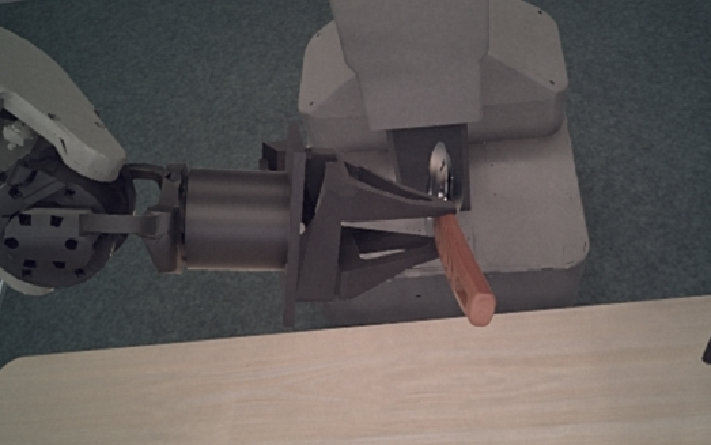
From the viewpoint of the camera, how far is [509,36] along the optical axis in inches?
43.33

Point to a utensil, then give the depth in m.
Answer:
(454, 264), 0.324 m

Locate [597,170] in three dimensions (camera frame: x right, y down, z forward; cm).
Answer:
(54.0, -11.5, 141.2)

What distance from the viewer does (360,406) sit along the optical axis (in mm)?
583

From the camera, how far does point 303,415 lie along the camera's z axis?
0.587 m

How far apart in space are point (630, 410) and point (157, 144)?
1424mm

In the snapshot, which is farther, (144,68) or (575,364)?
(144,68)

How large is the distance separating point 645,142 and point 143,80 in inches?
52.69

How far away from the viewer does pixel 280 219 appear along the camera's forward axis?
344 millimetres

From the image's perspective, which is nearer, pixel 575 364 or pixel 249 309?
pixel 575 364

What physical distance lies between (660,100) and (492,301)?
4.601ft

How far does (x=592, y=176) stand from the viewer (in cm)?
140.7

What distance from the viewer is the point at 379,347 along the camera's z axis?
2.001 ft

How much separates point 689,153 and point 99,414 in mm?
1296

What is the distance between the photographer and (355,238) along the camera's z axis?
1.320ft

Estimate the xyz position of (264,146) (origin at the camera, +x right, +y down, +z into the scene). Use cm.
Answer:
(-6.3, -5.3, 44.9)

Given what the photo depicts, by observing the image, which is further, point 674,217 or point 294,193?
point 674,217

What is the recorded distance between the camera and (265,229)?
1.127 ft
